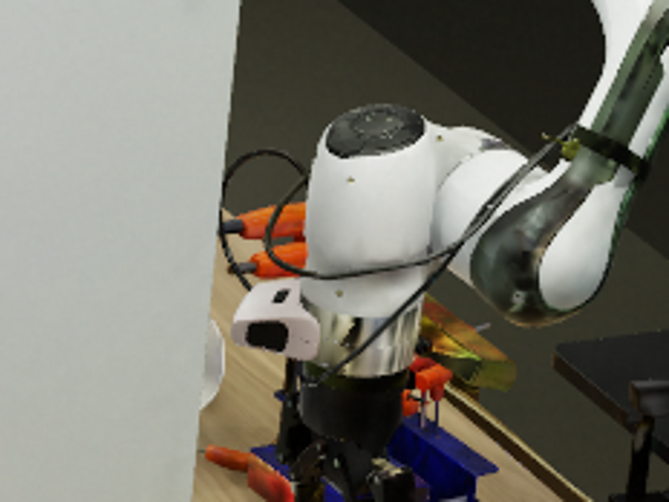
**Question:** I'd like the distance from the camera to point (x=90, y=102).
**Answer:** 12.5 ft

**Question:** Let me know the depth of point (x=359, y=212).
**Answer:** 13.1 ft

**Question:** Measure how far point (x=90, y=102) and point (x=298, y=255) are from each other.
**Answer:** 2.1 ft

**Question:** What depth does the camera see point (x=298, y=255) at?
**Answer:** 14.5 ft

**Question:** Depth estimate for point (x=33, y=414), please.
**Answer:** 12.8 ft

**Question:** Find the depth of point (x=517, y=203).
**Answer:** 13.1 ft

**Question:** What's the depth of point (x=364, y=321) in this frame?
**Answer:** 13.2 ft

